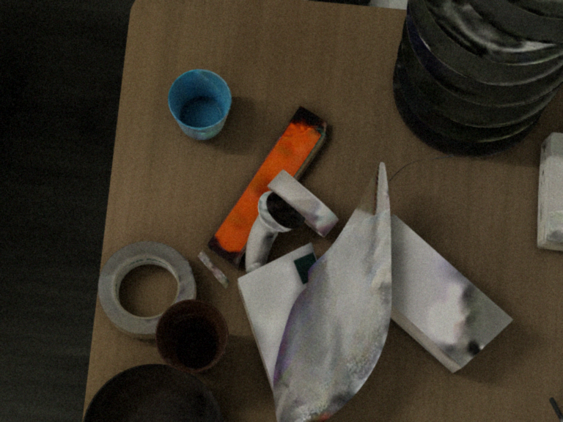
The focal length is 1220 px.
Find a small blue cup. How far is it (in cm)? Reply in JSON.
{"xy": [207, 109], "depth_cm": 157.7}
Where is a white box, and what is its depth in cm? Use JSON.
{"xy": [454, 331], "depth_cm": 145.3}
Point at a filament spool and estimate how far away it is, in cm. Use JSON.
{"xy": [458, 33], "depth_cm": 125.5}
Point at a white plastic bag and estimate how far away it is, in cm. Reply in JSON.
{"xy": [332, 341], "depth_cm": 143.1}
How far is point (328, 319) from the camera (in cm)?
144.2
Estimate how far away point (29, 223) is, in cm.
227.7
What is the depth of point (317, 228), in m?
1.475
